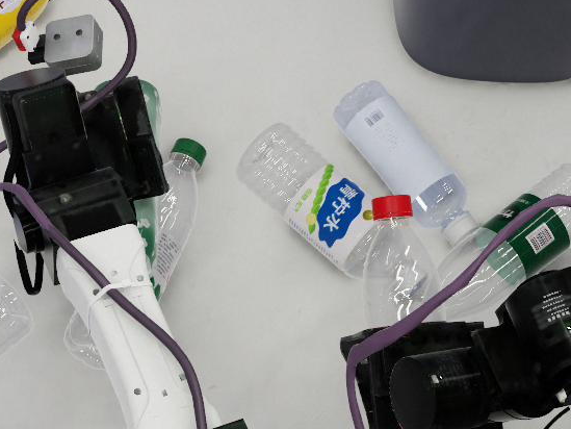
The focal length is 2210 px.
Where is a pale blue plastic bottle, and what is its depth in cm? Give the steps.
Position in the image: (374, 131)
Edges: (349, 91), (456, 222)
Apparent span = sqrt((456 - 349)**2 + (222 - 91)**2) = 169 px
True span ~ 15.7 cm
Distance = focal length * true span / apparent span = 2210 * 15.7 / 169 = 205.3 cm
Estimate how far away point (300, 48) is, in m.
2.134
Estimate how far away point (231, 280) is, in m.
2.001
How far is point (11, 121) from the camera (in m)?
1.688
